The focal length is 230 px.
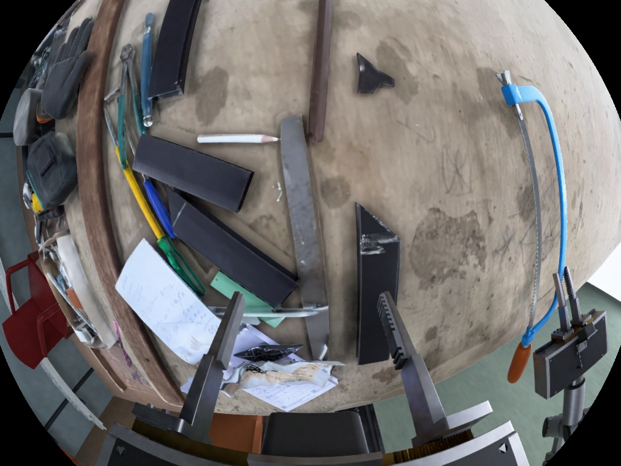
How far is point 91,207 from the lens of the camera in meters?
0.187

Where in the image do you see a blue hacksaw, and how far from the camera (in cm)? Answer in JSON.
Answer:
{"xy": [519, 93], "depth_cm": 13.4}

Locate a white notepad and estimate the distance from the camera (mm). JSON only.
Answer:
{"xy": [160, 308], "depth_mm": 212}

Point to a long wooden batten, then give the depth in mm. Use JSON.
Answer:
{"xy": [95, 229], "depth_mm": 194}

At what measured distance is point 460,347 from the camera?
0.269 meters

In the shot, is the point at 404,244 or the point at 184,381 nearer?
the point at 404,244

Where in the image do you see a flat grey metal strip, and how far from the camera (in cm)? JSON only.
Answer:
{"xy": [306, 198], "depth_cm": 20.2}

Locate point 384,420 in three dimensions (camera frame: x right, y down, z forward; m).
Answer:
(0.516, 1.311, 1.156)

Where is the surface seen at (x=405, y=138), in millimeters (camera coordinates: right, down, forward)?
(92, -91, 194)

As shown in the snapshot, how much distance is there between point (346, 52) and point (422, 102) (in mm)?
91

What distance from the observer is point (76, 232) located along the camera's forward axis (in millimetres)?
208

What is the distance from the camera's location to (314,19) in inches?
6.22

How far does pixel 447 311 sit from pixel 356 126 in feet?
0.818

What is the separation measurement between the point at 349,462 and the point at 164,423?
74 millimetres

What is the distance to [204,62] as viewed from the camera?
6.59 inches

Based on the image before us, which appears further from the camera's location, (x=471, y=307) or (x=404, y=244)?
(x=471, y=307)

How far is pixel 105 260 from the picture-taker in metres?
0.205

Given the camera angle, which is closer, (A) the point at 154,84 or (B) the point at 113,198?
(A) the point at 154,84

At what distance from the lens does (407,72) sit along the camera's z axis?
175mm

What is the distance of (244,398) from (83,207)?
363 mm

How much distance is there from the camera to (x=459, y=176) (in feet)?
0.667
